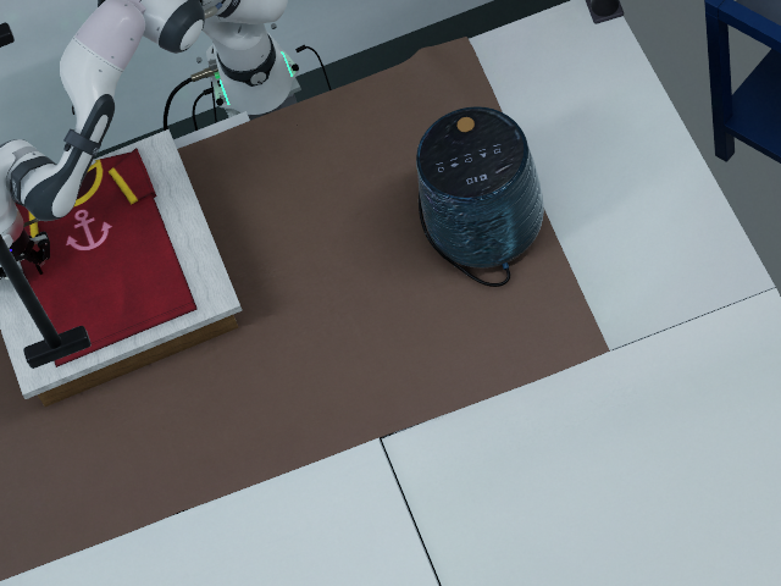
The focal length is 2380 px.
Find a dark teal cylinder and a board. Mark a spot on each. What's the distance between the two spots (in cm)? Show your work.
Dark teal cylinder: at (503, 213), depth ≈ 446.0 cm
Board: at (194, 266), depth ≈ 461.6 cm
Offset across the image ≈ 60.0 cm
Depth offset = 461.6 - 446.0 = 15.6 cm
Straight-line distance = sqrt(offset across the image^2 + depth offset^2) = sqrt(60.0^2 + 15.6^2) = 62.0 cm
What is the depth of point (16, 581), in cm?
445.5
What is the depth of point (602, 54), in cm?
484.7
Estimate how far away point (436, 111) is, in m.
4.838
